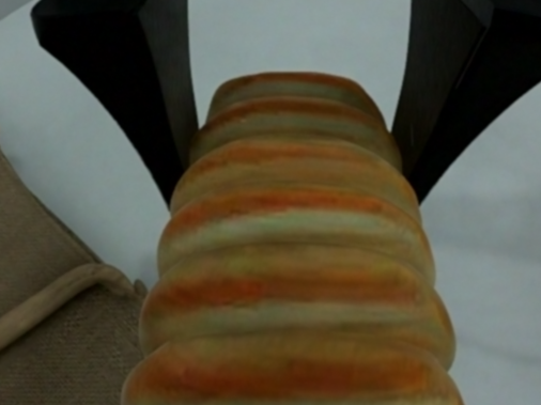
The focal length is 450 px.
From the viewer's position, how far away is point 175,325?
77mm

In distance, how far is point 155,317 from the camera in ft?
0.264

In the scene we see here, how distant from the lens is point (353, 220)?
0.285 ft

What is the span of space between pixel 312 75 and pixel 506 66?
2.40 inches

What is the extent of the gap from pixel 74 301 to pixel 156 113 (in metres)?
0.169

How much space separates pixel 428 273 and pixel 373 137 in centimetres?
3.8

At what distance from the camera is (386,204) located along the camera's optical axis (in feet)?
0.296

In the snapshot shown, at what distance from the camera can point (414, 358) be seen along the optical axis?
69 mm

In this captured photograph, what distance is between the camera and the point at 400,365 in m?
0.066

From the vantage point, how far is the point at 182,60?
0.359ft

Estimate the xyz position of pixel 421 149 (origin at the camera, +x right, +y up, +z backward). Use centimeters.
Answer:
(3.7, 1.3, -10.6)

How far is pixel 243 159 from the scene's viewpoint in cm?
9.9

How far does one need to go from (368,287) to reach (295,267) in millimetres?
13

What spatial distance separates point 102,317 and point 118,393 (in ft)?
0.137

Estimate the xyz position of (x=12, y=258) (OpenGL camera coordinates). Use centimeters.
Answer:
(-15.1, -3.0, -23.2)

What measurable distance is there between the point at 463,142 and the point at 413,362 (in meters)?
0.056

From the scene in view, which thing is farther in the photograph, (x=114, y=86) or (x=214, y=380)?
(x=114, y=86)

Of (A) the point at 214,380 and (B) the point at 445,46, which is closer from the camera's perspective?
(A) the point at 214,380

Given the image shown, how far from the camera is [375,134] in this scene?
0.373ft

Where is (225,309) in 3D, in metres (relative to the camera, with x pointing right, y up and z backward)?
(-0.008, -0.018, -0.074)
